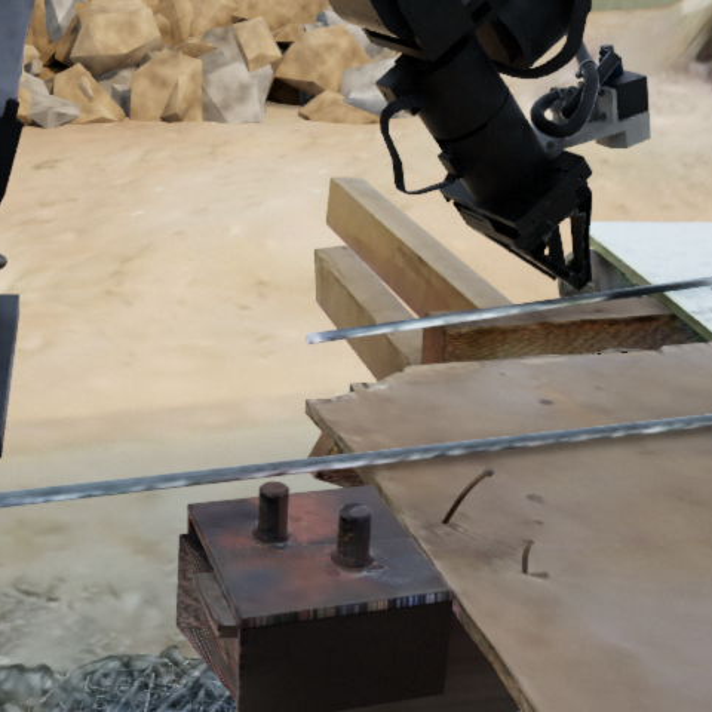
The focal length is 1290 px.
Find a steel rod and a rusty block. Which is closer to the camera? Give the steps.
Steel rod: pixel (702, 282), depth: about 96.6 cm
Rusty block: pixel (362, 586), depth: about 52.3 cm
Compare the depths: 52.3 < 96.6
Closer to the camera: rusty block
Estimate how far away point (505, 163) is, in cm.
82.1
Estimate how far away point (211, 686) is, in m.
1.93
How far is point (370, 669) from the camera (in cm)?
52.4
